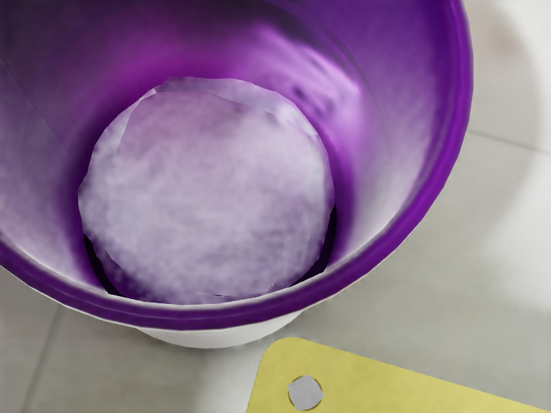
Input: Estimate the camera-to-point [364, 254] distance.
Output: I'd estimate 35.7 centimetres.
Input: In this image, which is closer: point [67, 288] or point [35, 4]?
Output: The nearer one is point [67, 288].
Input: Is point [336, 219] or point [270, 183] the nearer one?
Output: Should be point [270, 183].
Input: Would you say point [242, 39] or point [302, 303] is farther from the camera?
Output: I'd go with point [242, 39].
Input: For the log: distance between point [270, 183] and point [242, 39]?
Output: It's about 10.1 centimetres.
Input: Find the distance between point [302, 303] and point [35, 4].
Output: I get 23.0 centimetres.
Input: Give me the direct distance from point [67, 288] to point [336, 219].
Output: About 31.4 centimetres.
